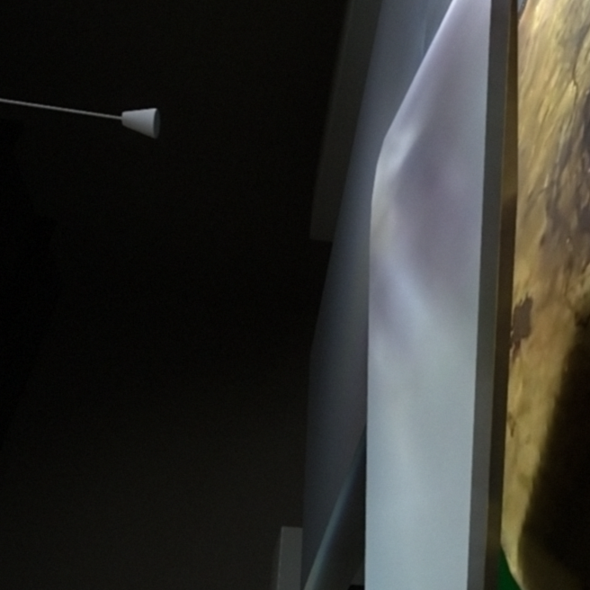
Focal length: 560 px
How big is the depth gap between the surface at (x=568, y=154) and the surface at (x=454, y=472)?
approx. 364 mm
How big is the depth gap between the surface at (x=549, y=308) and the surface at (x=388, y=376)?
approx. 333 mm
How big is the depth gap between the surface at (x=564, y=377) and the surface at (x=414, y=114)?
approx. 297 mm
